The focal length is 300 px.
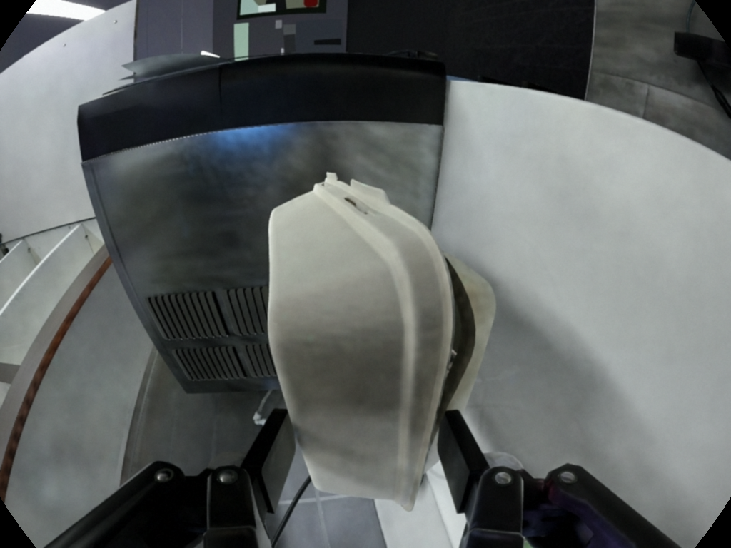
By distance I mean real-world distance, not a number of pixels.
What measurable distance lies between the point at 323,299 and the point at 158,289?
383mm

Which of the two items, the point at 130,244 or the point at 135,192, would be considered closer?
the point at 135,192

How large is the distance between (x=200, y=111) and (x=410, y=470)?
34.0 cm

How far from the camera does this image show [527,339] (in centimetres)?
21.7

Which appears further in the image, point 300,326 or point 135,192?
point 135,192

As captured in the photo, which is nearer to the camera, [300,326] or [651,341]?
[300,326]

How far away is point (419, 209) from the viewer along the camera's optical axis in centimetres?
36.5

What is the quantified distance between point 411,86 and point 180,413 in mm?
752

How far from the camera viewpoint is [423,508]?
1.333ft

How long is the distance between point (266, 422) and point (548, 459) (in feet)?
0.760

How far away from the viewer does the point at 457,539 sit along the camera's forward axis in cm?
32.8

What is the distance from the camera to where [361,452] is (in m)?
0.099

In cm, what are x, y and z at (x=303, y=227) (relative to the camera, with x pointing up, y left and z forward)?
(2.3, 3.1, 14.4)

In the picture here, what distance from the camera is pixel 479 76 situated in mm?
344

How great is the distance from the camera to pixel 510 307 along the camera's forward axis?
23.8cm

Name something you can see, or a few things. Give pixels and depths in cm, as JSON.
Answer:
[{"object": "beige takeout container", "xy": [388, 320], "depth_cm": 7.6}]

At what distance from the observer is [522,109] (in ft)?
0.607

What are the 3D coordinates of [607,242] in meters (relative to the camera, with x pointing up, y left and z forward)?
(0.019, -0.145, 0.134)
